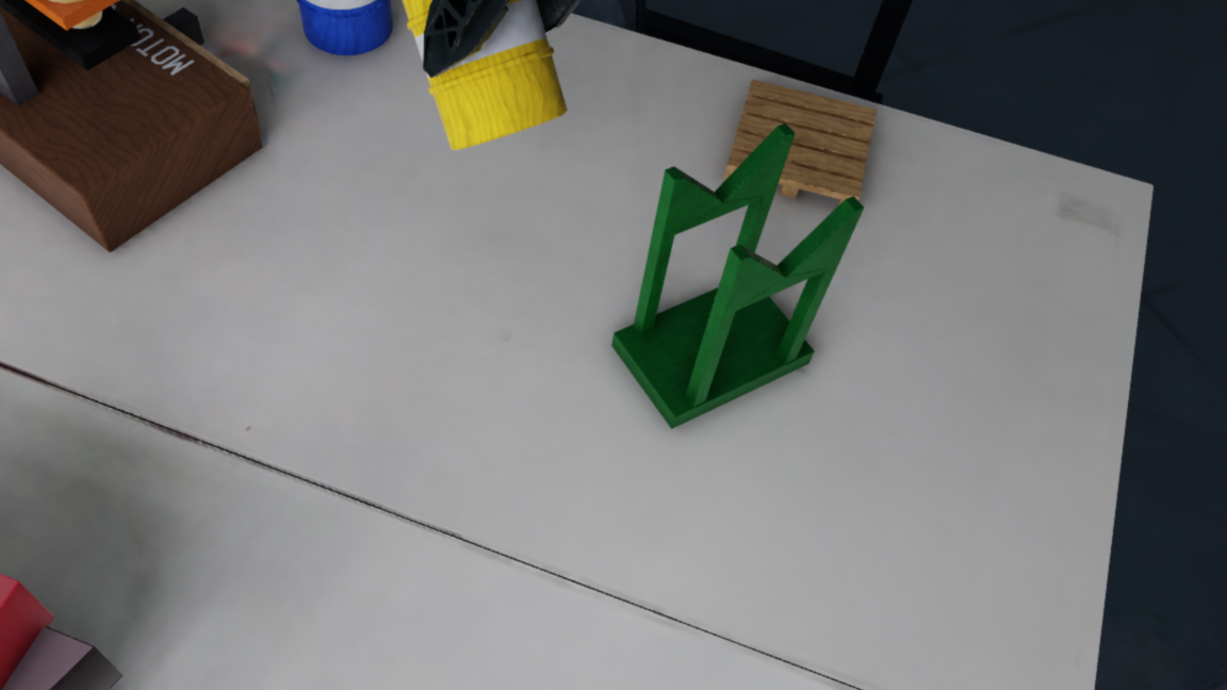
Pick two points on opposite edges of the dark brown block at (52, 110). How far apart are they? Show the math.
Real size ≈ 12.9 cm
Edge pixels: (6, 168), (139, 4)
Size in pixels = sqrt((139 - 6)^2 + (168 - 4)^2) = 211 px
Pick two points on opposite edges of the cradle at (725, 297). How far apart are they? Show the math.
Real size ≈ 15.5 cm
Edge pixels: (683, 423), (786, 123)
Size in pixels = sqrt((786 - 683)^2 + (423 - 123)^2) = 317 px
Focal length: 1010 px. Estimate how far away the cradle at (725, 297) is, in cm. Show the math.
Depth = focal length * real size / size in pixels = 1010 * 15.5 / 317 = 49.4 cm
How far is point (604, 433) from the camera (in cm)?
53.6
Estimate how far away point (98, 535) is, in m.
0.493
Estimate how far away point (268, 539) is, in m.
0.497
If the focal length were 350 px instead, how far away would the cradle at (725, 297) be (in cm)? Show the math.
Depth = focal length * real size / size in pixels = 350 * 15.5 / 317 = 17.1 cm
